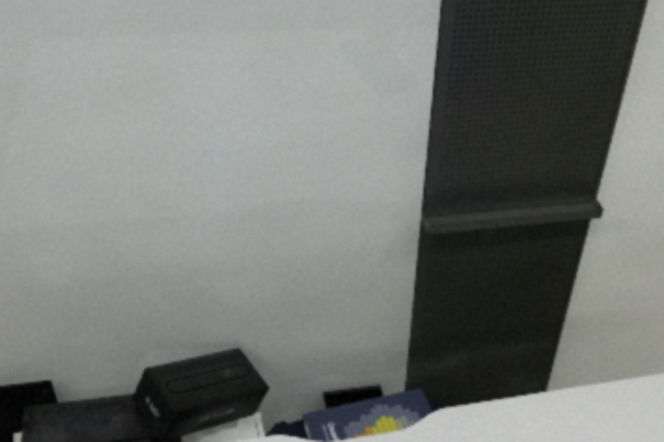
Prompt: How long would the black box at x=176, y=396 be if I held it up to a ruler (cm)? A rough figure will do.
Response: 21 cm.

Prompt: open gripper how much for the black box at x=176, y=396 (cm)? A rough figure will do.
Response: 12 cm.

Prompt: How far is the black box at x=176, y=396 from where the picture was taken (cm)? A rough figure will do.
Response: 146 cm.

